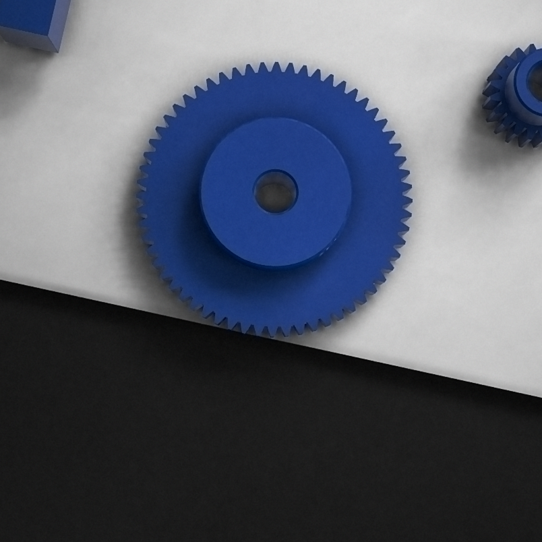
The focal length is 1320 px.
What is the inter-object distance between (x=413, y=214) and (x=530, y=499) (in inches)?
2.85

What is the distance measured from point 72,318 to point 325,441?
0.217 feet

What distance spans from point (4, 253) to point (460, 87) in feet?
0.37

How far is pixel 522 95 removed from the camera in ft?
0.94

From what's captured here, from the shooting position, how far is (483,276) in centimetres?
30.7

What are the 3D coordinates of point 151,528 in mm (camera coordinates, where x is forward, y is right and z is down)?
(308, -28, 60)

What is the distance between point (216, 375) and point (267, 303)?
0.085ft

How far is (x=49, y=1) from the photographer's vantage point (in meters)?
0.28

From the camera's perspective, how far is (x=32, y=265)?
1.003ft

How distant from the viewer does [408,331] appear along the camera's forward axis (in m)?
0.31

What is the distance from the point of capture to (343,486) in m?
0.31

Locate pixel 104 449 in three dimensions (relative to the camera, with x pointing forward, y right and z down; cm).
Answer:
(30.9, -3.9, 4.2)

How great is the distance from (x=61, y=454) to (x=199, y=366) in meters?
0.04

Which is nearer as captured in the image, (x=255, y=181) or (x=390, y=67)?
(x=255, y=181)

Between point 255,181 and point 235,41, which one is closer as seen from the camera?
point 255,181

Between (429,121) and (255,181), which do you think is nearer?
(255,181)

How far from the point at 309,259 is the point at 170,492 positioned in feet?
0.22

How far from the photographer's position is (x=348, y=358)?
1.022ft

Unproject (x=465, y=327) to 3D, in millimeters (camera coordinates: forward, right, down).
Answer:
(306, 45, 13)

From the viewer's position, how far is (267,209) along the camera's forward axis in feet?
1.01

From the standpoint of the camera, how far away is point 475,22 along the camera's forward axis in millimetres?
311
